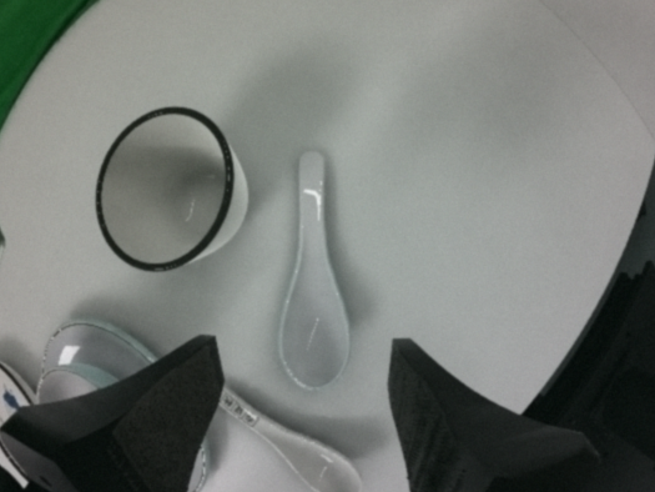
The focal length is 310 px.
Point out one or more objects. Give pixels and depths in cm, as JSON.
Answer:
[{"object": "plain light blue spoon", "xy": [307, 330], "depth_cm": 18.7}, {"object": "white cup", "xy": [145, 201], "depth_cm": 15.8}, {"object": "white spoon", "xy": [338, 468], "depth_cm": 18.4}]

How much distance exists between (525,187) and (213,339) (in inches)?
8.67

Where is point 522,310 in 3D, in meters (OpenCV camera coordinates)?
(0.143, 0.046, 0.193)

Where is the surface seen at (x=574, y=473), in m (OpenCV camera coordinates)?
(0.038, 0.035, 0.027)

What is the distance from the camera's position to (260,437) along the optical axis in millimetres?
196

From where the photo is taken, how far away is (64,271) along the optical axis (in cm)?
19.9

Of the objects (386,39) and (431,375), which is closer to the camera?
(431,375)

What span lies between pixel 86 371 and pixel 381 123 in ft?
0.86

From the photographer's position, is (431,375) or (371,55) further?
(371,55)

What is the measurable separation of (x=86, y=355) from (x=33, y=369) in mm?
114

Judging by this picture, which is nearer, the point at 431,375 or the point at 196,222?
the point at 431,375

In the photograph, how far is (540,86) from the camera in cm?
19.2

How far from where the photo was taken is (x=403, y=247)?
0.19 m

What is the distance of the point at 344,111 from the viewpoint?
19.5cm

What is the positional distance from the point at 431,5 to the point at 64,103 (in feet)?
1.12

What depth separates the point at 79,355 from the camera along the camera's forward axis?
0.19m

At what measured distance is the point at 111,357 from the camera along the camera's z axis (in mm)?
191

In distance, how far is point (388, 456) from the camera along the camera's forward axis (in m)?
0.19
